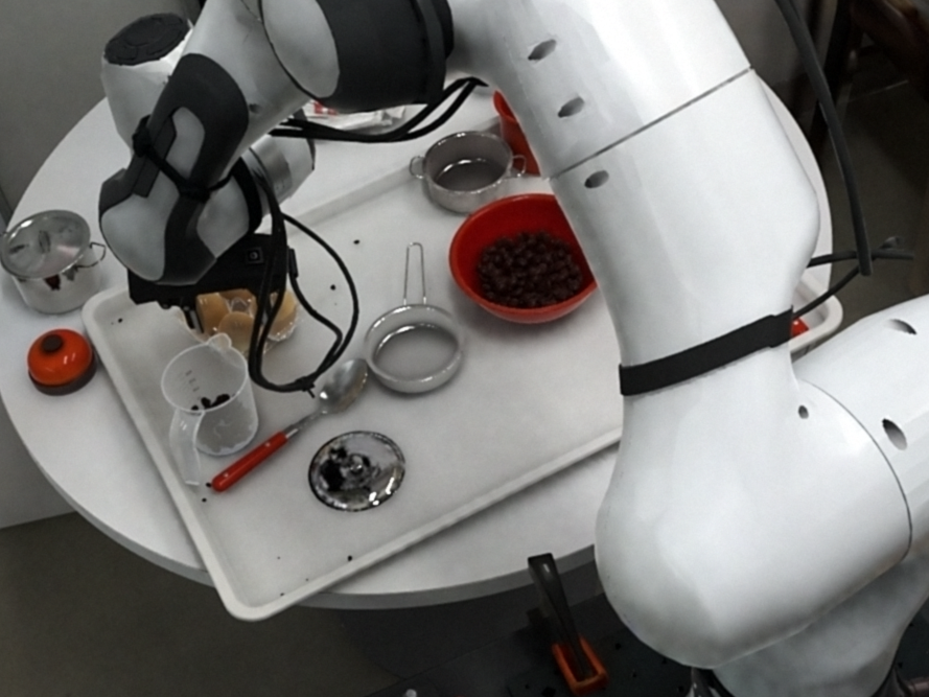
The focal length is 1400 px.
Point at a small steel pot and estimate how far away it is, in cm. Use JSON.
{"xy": [473, 184], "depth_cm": 154.0}
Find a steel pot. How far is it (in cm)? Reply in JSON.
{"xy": [70, 291], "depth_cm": 148.2}
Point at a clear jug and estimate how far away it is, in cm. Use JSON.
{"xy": [199, 367], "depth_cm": 135.1}
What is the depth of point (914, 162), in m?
2.484
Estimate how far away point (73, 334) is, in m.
1.437
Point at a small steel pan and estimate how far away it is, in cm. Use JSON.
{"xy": [423, 356], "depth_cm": 139.7}
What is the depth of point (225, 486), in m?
1.322
